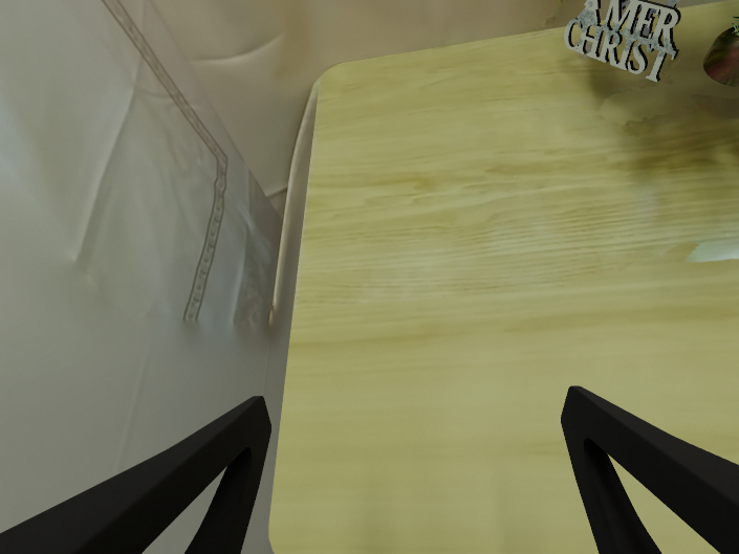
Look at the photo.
**What about the spot at (658, 30), within 200 millimeters of the jaw tips? True or false?**
false

